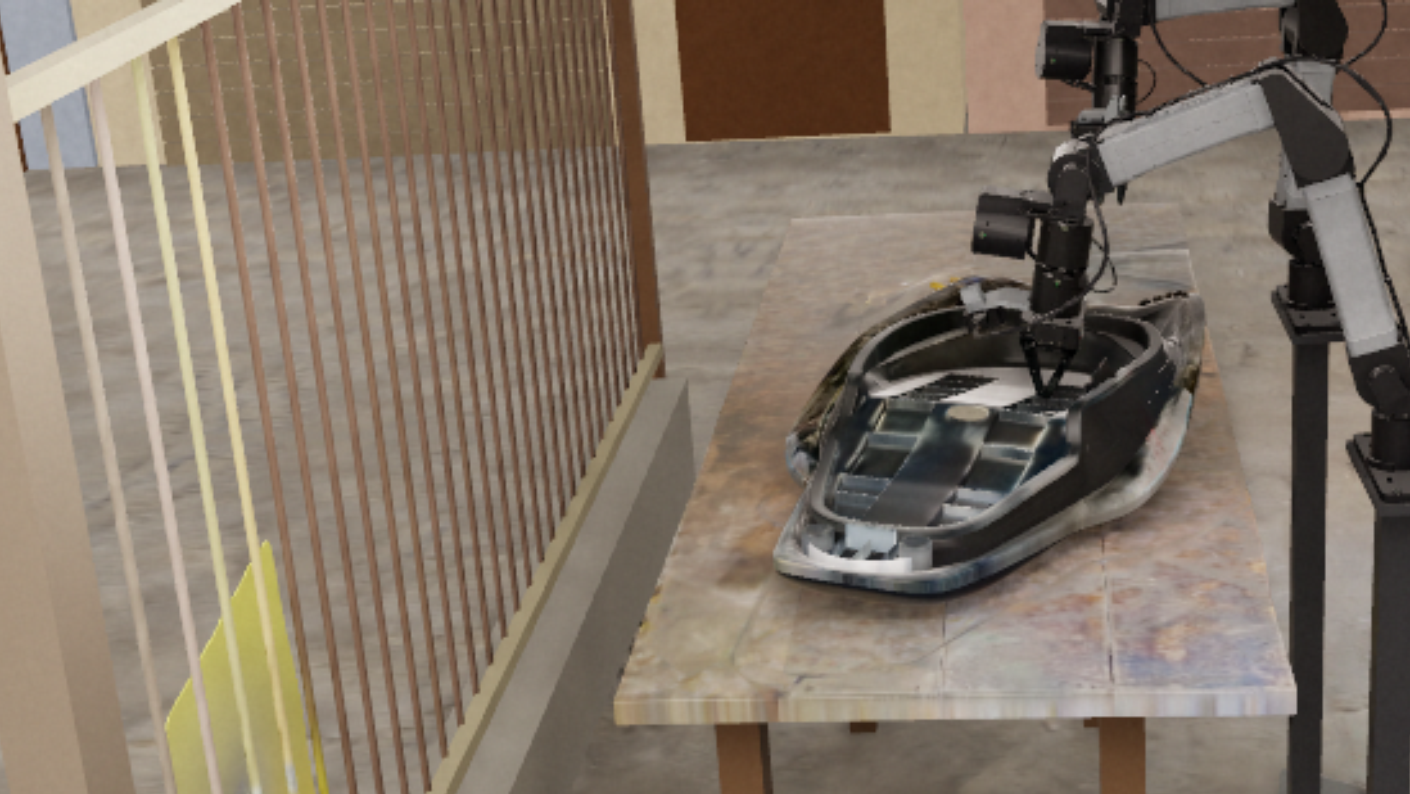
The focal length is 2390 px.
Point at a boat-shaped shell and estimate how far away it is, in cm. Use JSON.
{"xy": [923, 502], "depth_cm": 244.9}
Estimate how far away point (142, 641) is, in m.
2.291
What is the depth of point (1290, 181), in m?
3.093
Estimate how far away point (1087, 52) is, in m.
3.005
